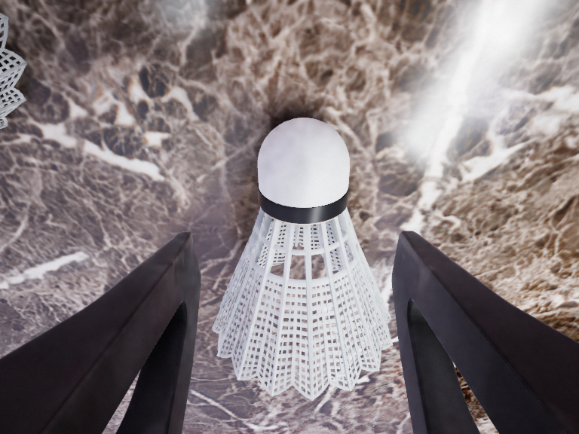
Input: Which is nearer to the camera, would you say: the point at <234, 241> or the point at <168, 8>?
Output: the point at <168, 8>
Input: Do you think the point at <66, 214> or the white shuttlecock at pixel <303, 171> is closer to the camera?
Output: the white shuttlecock at pixel <303, 171>
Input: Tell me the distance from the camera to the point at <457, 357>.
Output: 7.0 centimeters
